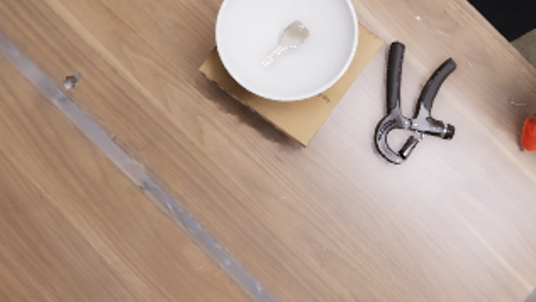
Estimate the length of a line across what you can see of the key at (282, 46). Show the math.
True size ≈ 6.5 cm
Edges: (263, 65), (304, 25)
Apparent size = sqrt((304 - 263)^2 + (65 - 25)^2) = 57 px
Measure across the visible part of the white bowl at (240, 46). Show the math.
True size ≈ 14.4 cm
Edges: (215, 32), (357, 32)
Apparent size = 357 - 215 = 142 px
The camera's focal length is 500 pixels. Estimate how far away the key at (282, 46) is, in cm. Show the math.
Distance from the camera = focal length * true size / apparent size = 500 * 6.5 / 57 = 57.0 cm
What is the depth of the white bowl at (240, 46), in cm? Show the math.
Distance from the camera = focal length * true size / apparent size = 500 * 14.4 / 142 = 50.7 cm
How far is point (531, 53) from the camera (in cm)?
159.0
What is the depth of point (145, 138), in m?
0.63
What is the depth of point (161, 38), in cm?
64.4
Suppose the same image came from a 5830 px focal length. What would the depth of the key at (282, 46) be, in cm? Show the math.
Distance from the camera = focal length * true size / apparent size = 5830 * 6.5 / 57 = 664.8 cm
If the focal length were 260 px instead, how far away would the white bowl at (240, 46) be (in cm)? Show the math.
Distance from the camera = focal length * true size / apparent size = 260 * 14.4 / 142 = 26.4 cm
